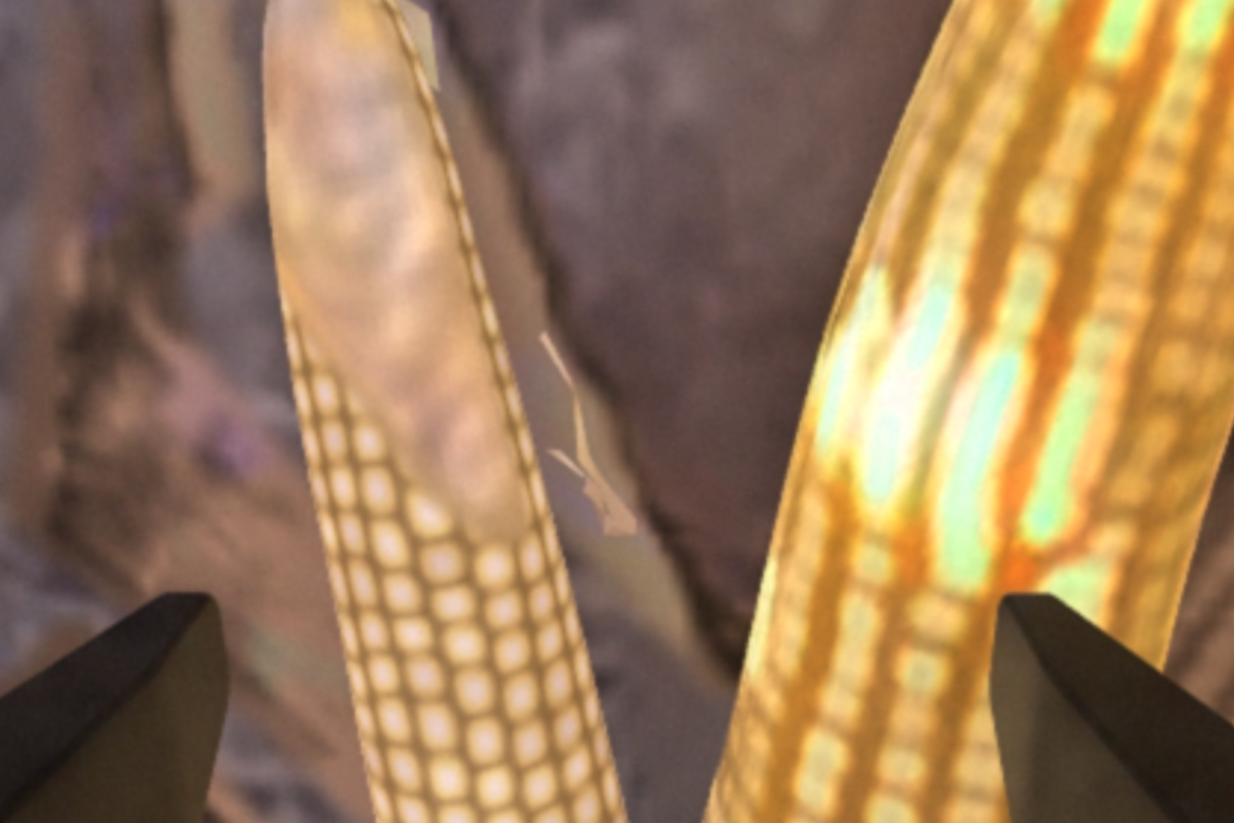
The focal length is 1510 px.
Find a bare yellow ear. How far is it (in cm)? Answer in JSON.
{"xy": [436, 501], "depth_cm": 19.2}
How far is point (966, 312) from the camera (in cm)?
17.3
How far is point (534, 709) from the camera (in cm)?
20.0
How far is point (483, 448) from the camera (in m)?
0.195
